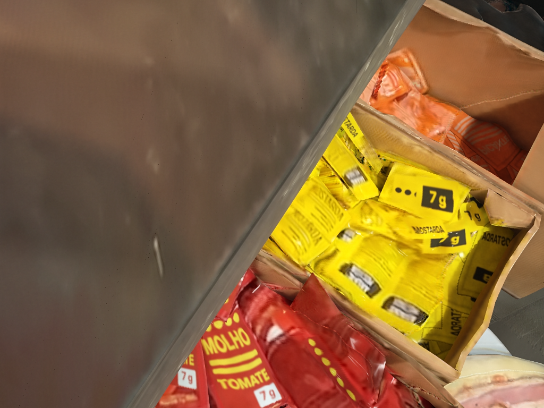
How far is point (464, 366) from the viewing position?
51.1cm

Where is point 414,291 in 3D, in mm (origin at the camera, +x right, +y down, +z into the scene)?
(86, 53, 321)

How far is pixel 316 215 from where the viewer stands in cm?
31.9

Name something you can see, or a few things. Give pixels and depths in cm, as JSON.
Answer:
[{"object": "mustard sachet", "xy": [359, 185], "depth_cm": 33.3}]

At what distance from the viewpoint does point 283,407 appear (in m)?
0.281

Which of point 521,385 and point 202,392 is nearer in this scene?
point 202,392

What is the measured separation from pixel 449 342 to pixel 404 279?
0.045 metres

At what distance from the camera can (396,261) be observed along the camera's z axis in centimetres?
33.6

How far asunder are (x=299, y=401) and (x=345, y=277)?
77 mm

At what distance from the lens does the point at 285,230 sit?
0.990ft

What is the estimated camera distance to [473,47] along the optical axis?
1.351 ft

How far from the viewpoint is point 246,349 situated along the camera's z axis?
28.4cm

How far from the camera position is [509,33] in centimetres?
47.6

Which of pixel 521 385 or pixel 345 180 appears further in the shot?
pixel 521 385

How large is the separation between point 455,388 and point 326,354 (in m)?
0.275

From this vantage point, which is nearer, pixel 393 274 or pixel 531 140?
pixel 393 274

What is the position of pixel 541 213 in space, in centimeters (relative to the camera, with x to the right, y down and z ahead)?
(16.5, 0.6, 32.4)

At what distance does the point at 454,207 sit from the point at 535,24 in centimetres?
24.6
